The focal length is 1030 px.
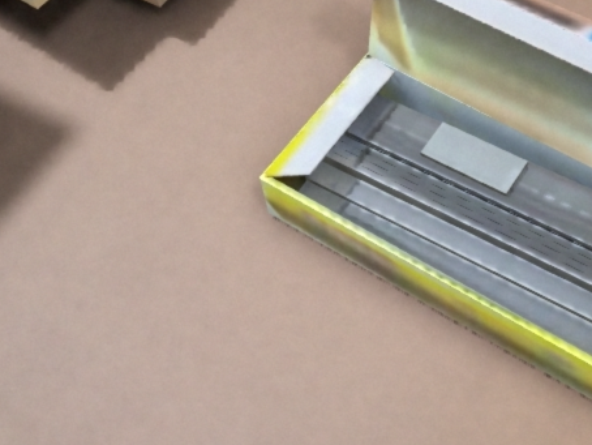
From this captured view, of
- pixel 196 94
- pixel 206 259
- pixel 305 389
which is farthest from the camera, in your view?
pixel 196 94

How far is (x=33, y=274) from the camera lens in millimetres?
332

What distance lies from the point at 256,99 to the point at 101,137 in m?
0.06

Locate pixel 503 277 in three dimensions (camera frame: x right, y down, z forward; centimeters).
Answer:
(5.9, 1.6, 29.2)

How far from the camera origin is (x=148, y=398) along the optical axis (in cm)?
30.4

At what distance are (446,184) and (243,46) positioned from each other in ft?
0.34

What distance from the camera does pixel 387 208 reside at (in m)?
0.31

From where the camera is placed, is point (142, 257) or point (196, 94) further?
point (196, 94)

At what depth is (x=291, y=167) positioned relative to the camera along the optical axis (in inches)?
12.09

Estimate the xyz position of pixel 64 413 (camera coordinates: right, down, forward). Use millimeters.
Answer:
(-68, 56, 306)

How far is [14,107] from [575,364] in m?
0.21

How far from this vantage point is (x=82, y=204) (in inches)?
13.50

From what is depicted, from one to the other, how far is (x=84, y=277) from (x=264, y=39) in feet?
0.35

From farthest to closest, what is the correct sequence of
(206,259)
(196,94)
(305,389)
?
(196,94) → (206,259) → (305,389)

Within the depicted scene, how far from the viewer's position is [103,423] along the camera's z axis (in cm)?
30.2

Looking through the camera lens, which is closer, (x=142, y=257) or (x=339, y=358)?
(x=339, y=358)

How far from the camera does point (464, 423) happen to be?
0.29 meters

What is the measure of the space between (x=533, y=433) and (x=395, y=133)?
3.82 inches

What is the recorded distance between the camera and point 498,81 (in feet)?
0.97

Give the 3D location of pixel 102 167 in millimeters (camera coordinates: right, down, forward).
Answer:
(-66, -19, 349)

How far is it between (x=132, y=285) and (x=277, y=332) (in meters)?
0.05

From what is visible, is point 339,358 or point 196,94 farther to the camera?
point 196,94

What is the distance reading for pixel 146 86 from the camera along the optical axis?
0.36 m
